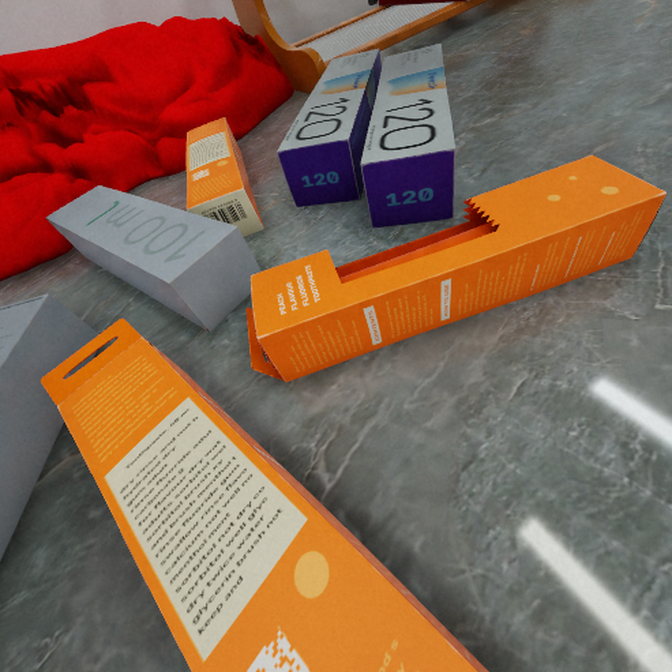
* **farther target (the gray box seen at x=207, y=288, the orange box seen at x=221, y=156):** the orange box
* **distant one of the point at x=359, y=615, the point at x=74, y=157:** the point at x=74, y=157
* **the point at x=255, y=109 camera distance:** 35.9 cm
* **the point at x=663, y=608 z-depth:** 8.0 cm
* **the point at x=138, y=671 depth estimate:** 10.0 cm
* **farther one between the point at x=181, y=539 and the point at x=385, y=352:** the point at x=385, y=352
